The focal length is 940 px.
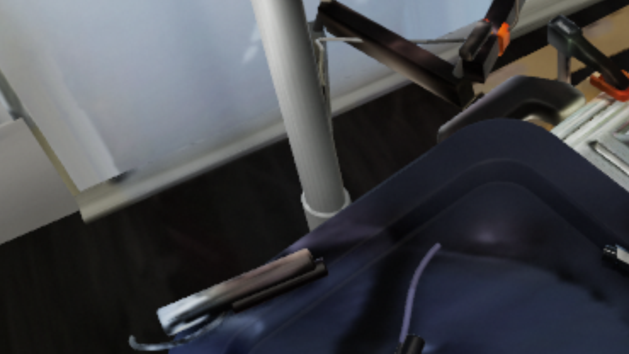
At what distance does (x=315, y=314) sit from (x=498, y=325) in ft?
0.39

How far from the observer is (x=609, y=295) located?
0.60 meters

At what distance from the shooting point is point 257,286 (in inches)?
24.24

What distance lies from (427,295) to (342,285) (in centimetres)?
5.7

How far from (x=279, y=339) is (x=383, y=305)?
7.1 centimetres

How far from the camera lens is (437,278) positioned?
2.067 ft

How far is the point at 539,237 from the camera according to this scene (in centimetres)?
63.5

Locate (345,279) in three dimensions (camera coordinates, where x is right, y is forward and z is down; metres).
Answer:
(0.021, 0.640, 0.069)

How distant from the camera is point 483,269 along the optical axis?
0.63 m

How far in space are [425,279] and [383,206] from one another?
0.193 feet

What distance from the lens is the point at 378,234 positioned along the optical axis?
644mm

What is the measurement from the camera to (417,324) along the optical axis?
2.011ft

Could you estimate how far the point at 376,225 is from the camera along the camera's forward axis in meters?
0.65

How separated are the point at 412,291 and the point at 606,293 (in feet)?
0.39

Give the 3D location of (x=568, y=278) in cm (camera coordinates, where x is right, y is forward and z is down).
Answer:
(16.1, 61.4, 6.3)

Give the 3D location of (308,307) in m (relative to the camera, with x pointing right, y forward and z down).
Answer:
(-0.004, 0.632, 0.086)

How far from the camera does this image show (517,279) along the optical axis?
62.0 centimetres

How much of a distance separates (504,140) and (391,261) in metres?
0.12
